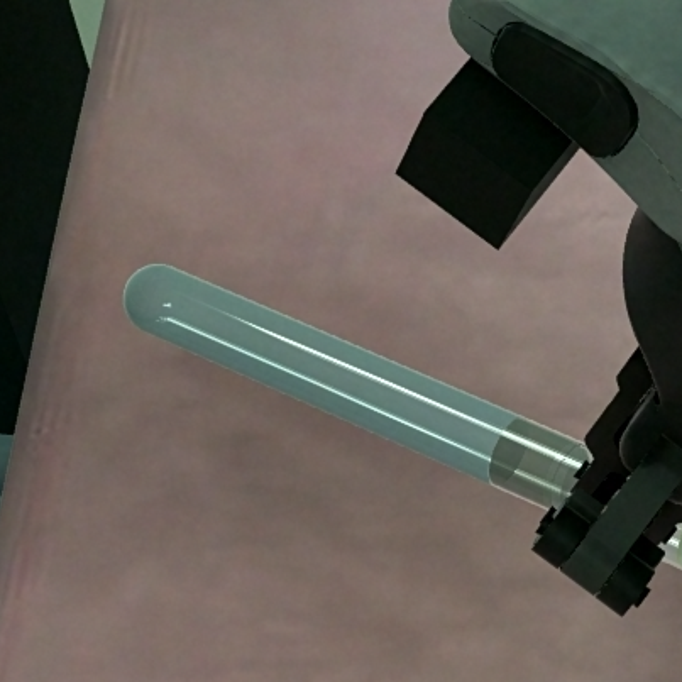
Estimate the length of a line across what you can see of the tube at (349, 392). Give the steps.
Actual size ≈ 1.9 cm
Edge pixels: (339, 417), (369, 350)
Apparent size = √((369 - 339)² + (417 - 350)²) = 73 px
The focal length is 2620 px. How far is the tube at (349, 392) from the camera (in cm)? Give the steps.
Depth = focal length · actual size / apparent size = 2620 · 1.9 / 73 = 68.2 cm
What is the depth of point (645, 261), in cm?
52.4
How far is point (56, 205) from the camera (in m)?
1.136
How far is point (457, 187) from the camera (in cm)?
50.2
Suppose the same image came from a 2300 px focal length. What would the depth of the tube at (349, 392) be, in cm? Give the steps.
Depth = focal length · actual size / apparent size = 2300 · 1.9 / 73 = 59.9 cm
